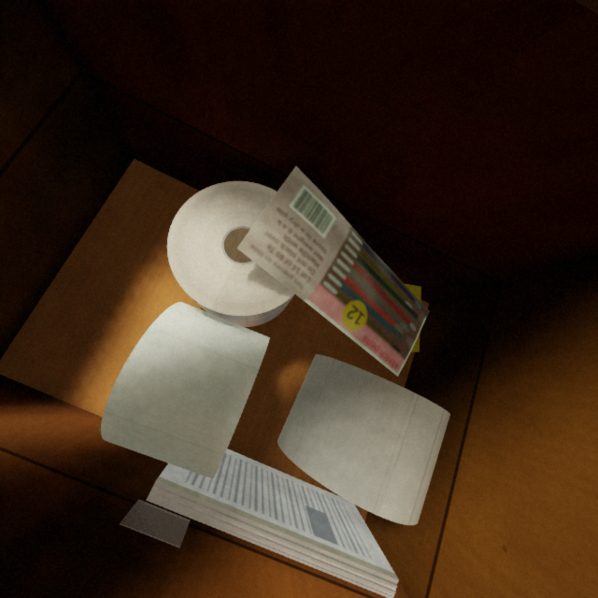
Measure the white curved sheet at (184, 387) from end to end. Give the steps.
Actual size ~ 6.8 cm
Endpoints: (124, 363), (242, 411)
Size in pixels = sqrt((242 - 124)**2 + (411 - 363)**2) = 127 px
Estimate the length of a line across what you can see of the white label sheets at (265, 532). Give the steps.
Actual size ~ 15.3 cm
Endpoints: (152, 486), (396, 586)
Size in pixels = sqrt((396 - 152)**2 + (586 - 486)**2) = 264 px
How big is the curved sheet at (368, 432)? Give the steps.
Actual size ~ 6.8 cm
Endpoints: (341, 496), (391, 382)
Size in pixels = sqrt((391 - 341)**2 + (496 - 382)**2) = 124 px
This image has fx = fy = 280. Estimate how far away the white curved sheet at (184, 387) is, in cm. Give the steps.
Distance from the camera = focal length * actual size / size in pixels = 280 * 6.8 / 127 = 15.0 cm
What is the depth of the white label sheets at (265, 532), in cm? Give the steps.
Distance from the camera = focal length * actual size / size in pixels = 280 * 15.3 / 264 = 16.2 cm
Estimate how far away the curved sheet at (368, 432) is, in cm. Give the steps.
Distance from the camera = focal length * actual size / size in pixels = 280 * 6.8 / 124 = 15.4 cm
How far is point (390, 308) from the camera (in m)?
0.23
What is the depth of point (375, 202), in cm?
18.6
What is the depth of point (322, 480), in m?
0.16
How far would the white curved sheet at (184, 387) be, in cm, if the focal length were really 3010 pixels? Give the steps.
Distance from the camera = focal length * actual size / size in pixels = 3010 * 6.8 / 127 = 161.2 cm
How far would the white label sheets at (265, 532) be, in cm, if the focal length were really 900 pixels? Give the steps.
Distance from the camera = focal length * actual size / size in pixels = 900 * 15.3 / 264 = 52.2 cm
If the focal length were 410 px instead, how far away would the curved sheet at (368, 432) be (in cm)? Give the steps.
Distance from the camera = focal length * actual size / size in pixels = 410 * 6.8 / 124 = 22.5 cm
